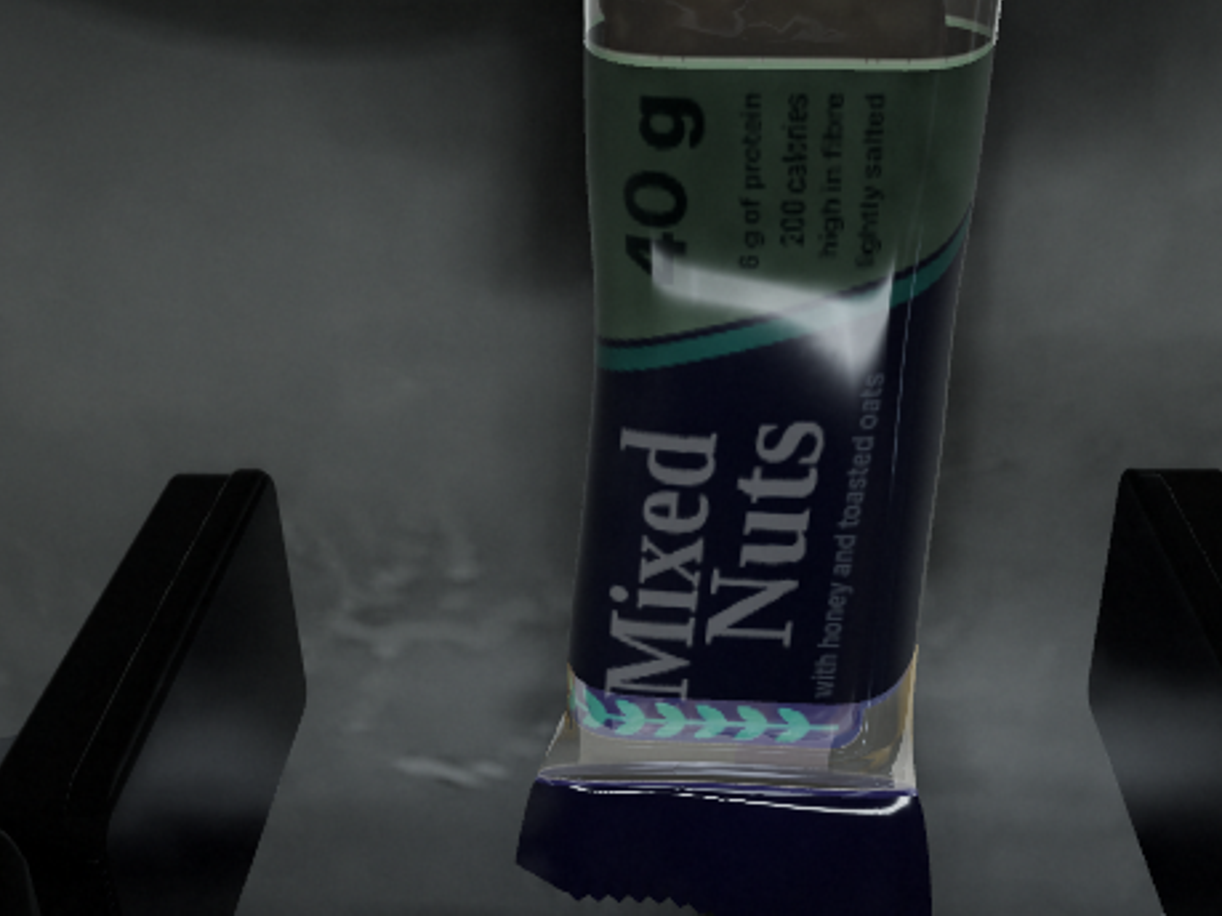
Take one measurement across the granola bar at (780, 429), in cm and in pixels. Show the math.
Actual span ≈ 3.3 cm
Opposite edges: (591, 415), (941, 442)
Span in the image = sqrt((941 - 591)^2 + (442 - 415)^2) = 351 px
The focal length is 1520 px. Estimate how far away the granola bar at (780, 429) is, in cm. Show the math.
Depth = focal length * actual span / span in the image = 1520 * 3.3 / 351 = 14.3 cm
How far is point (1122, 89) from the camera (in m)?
0.139
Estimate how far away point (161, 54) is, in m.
0.139
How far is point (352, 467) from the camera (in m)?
0.159
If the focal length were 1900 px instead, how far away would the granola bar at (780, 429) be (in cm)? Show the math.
Depth = focal length * actual span / span in the image = 1900 * 3.3 / 351 = 17.9 cm
